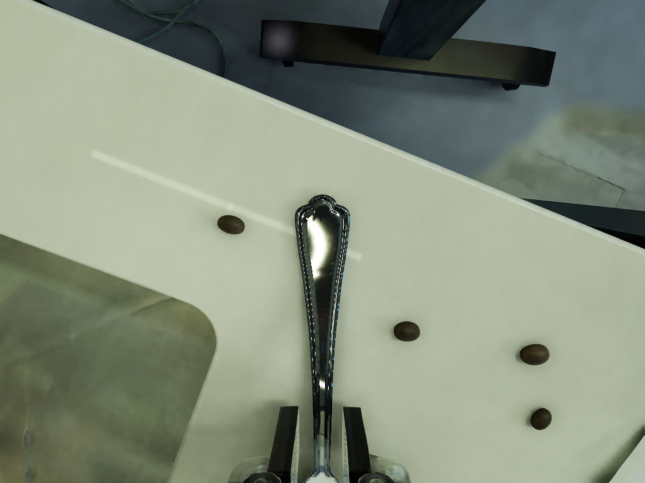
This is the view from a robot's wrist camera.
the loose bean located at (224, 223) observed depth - 15 centimeters
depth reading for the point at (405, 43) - 75 centimeters
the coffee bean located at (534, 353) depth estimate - 16 centimeters
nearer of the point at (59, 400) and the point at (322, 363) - The point at (322, 363)
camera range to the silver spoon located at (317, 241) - 15 centimeters
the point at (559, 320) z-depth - 16 centimeters
